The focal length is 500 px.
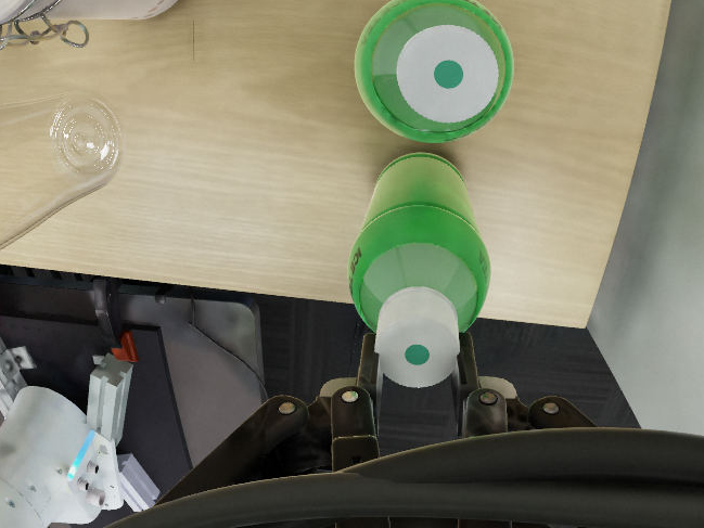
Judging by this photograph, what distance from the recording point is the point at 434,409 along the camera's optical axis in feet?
4.794

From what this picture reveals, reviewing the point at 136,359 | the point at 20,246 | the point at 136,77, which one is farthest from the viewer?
the point at 136,359

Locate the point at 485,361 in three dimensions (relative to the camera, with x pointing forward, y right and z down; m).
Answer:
(1.374, 0.377, 0.276)

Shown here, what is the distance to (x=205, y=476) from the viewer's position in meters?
0.119

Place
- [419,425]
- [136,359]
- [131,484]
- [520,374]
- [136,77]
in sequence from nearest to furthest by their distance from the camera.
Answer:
[136,77] < [136,359] < [131,484] < [520,374] < [419,425]

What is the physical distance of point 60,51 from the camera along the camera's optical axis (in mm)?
342

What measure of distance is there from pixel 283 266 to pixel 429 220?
21.4 centimetres

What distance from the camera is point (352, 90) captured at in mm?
342

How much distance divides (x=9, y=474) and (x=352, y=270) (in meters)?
0.495

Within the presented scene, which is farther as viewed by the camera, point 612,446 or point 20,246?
point 20,246

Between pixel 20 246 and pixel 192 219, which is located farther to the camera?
pixel 20 246

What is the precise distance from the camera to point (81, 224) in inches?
15.92

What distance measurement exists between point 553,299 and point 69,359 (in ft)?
1.868

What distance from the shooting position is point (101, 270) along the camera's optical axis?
1.383 feet

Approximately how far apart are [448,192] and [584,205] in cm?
16.4

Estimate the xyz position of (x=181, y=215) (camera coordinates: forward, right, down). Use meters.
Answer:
(0.393, -0.138, -0.041)

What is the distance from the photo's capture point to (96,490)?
21.76 inches

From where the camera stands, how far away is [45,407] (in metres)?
0.528

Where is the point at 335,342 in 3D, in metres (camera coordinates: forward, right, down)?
(1.389, -0.046, 0.216)

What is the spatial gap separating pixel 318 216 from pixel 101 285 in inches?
10.98

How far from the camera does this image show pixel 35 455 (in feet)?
1.563

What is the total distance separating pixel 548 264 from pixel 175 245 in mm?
305

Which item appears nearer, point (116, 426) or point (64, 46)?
point (64, 46)
